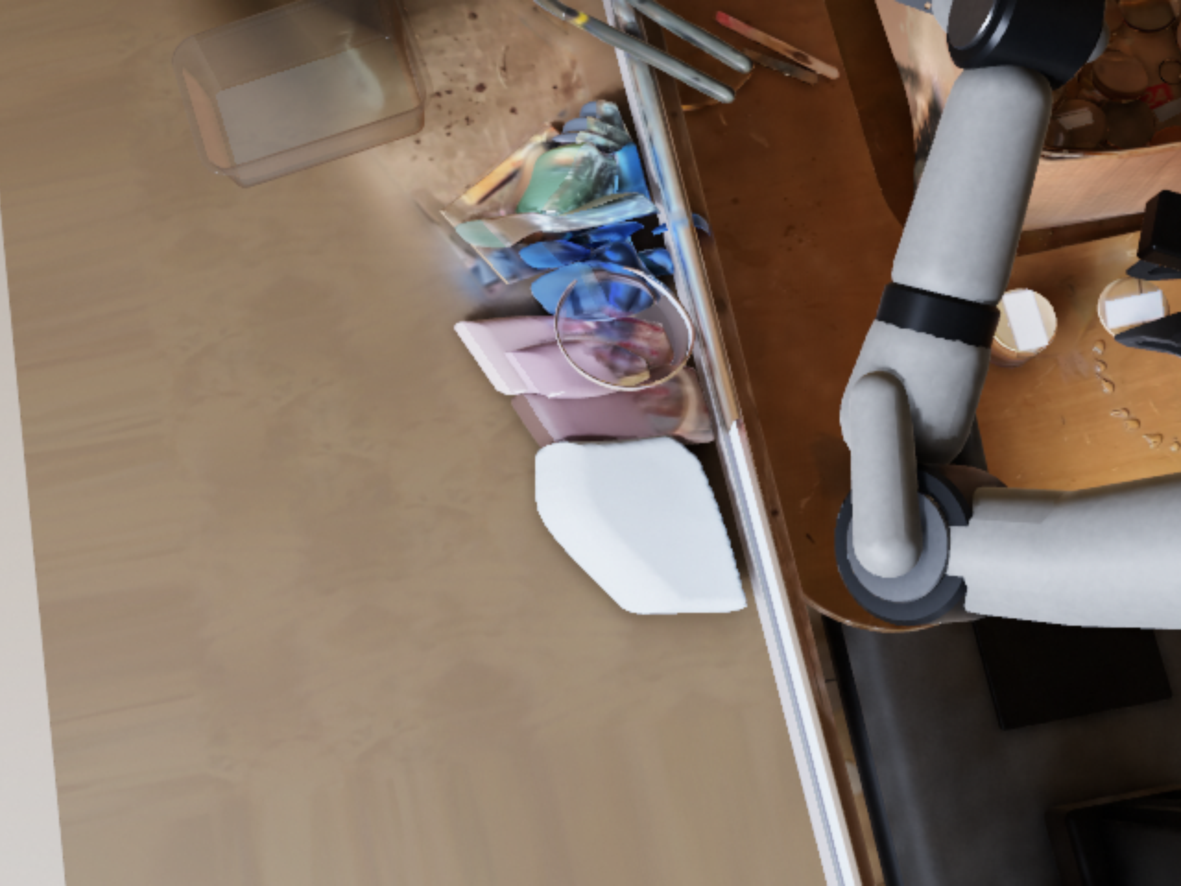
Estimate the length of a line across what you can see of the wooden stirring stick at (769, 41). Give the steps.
Physical size ≈ 11.6 cm
Edge pixels: (716, 16), (839, 76)
Apparent size = sqrt((839 - 716)^2 + (76 - 16)^2) = 137 px
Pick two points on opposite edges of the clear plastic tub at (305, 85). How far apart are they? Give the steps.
Physical size ≈ 17.6 cm
Edge pixels: (188, 121), (420, 47)
Apparent size = sqrt((420 - 188)^2 + (121 - 47)^2) = 244 px
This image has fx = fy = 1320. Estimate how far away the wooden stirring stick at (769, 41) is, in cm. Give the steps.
Depth = focal length * physical size / apparent size = 1320 * 11.6 / 137 = 111.8 cm
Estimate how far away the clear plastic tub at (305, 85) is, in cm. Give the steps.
Depth = focal length * physical size / apparent size = 1320 * 17.6 / 244 = 95.2 cm
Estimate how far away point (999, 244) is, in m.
0.696
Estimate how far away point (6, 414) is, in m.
0.963
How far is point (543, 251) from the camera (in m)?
0.940
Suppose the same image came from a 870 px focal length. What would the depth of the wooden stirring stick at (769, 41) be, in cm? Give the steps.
Depth = focal length * physical size / apparent size = 870 * 11.6 / 137 = 73.7 cm
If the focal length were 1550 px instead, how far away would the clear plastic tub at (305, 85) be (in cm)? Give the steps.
Depth = focal length * physical size / apparent size = 1550 * 17.6 / 244 = 111.8 cm
